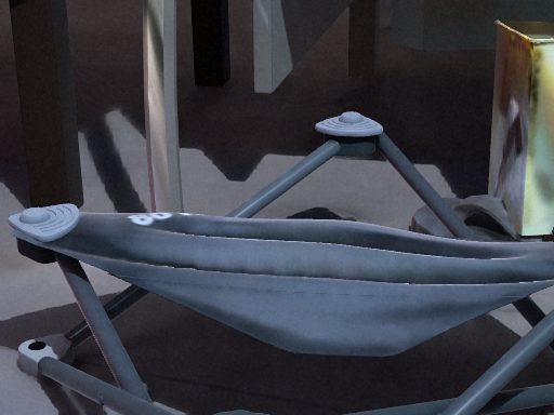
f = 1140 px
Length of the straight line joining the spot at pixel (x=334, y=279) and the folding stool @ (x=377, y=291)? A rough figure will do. 0.03 metres
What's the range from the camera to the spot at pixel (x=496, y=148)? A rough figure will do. 1.16 metres
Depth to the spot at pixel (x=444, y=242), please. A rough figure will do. 0.86 metres
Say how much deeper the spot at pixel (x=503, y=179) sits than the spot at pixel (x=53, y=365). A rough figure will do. 0.27 metres
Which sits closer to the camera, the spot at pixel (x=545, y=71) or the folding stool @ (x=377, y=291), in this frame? the folding stool @ (x=377, y=291)
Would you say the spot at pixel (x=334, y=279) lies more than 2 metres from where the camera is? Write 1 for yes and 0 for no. 0
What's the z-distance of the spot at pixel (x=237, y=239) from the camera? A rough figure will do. 0.85 metres
